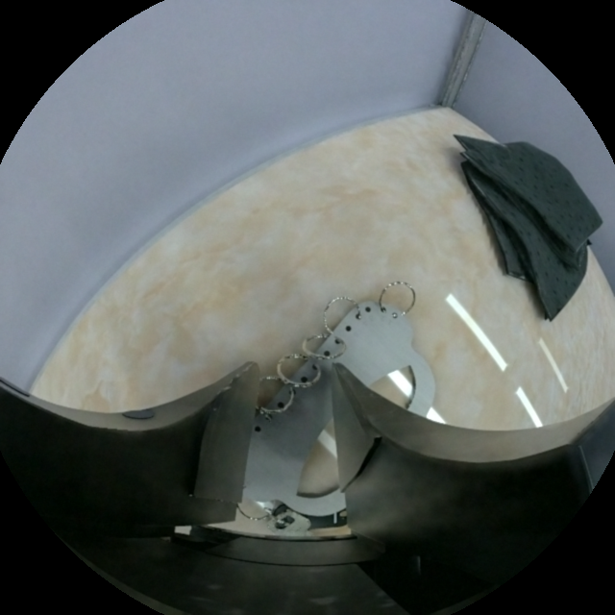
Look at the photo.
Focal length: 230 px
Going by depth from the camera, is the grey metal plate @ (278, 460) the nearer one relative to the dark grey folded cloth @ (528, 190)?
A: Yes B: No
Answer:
A
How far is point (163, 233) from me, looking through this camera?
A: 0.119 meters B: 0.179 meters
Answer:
B
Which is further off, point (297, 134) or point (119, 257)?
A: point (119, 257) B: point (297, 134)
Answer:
B
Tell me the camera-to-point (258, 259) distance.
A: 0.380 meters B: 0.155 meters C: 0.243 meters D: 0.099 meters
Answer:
B
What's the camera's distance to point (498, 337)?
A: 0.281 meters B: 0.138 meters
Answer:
B
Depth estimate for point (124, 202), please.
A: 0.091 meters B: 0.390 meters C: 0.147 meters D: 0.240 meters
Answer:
C
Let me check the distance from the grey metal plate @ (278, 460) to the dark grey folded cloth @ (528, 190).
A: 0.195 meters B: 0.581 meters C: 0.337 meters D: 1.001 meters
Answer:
C
